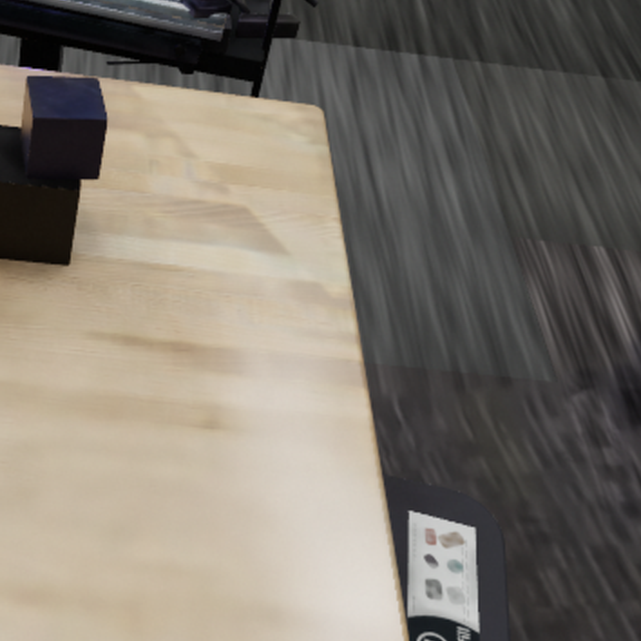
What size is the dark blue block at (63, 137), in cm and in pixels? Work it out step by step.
Actual size ~ 6.9 cm
Opposite edges: (63, 76), (63, 179)
Size in the image = 179 - 76 = 103 px
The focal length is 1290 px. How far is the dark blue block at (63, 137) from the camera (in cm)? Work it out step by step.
Depth = focal length * actual size / size in the image = 1290 * 6.9 / 103 = 86.4 cm
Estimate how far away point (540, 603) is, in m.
1.998
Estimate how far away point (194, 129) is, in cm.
105.7
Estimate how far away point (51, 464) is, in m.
0.772
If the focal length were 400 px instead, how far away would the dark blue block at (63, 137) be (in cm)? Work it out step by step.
Depth = focal length * actual size / size in the image = 400 * 6.9 / 103 = 26.8 cm
